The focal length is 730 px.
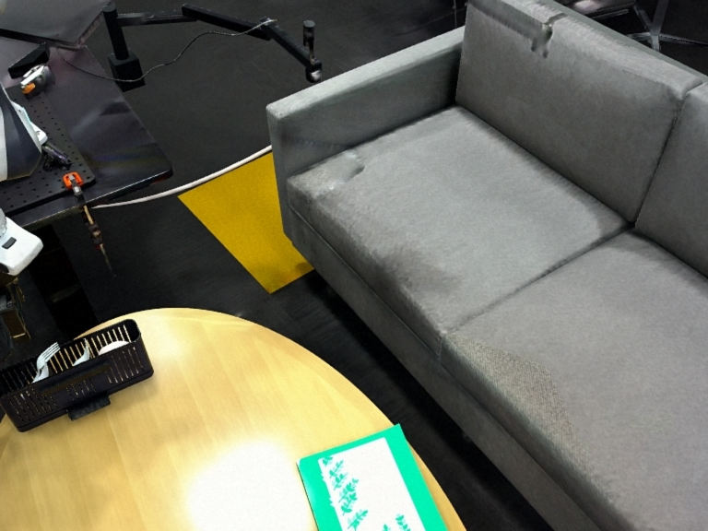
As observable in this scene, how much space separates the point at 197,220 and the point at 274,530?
5.022 feet

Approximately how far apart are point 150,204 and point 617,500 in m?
1.88

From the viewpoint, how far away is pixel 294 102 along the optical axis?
1.92 m

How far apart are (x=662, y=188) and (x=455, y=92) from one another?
0.75 m

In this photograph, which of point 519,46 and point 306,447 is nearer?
point 306,447

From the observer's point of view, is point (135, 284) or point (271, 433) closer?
point (271, 433)

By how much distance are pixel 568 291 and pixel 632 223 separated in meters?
0.32

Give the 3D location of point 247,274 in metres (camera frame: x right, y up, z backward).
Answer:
(-0.341, -0.028, -2.343)

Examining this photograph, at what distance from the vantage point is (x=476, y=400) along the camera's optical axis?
160.0 centimetres

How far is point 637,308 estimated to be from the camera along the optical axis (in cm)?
161.1

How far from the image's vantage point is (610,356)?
1515 mm

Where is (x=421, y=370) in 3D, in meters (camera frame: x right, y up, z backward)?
(0.165, -0.254, -1.779)

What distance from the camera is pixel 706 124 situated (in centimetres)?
154.8

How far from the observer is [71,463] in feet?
4.17

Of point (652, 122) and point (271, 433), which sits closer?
point (271, 433)

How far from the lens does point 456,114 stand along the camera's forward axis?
2185mm

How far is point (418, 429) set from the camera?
75.65 inches

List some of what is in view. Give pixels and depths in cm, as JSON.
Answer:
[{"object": "sofa seat cushion", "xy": [437, 264], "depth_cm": 173.5}, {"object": "black slotted basket", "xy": [51, 390], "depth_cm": 127.5}]
